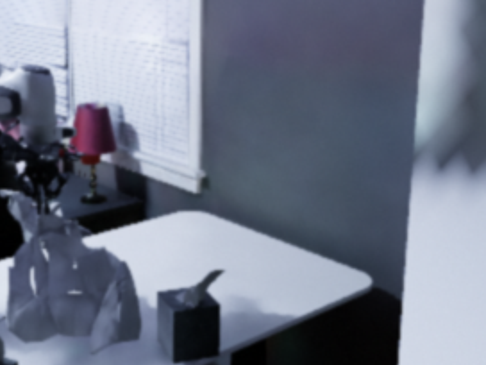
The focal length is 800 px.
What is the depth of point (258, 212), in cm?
263.6
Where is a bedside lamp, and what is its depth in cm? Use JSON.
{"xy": [93, 140], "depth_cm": 298.5}
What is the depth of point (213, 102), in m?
2.735
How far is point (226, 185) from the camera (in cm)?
274.0
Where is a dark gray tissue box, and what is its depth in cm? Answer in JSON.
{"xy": [188, 337], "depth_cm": 175.6}
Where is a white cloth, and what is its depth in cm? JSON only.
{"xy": [59, 278], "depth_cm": 185.4}
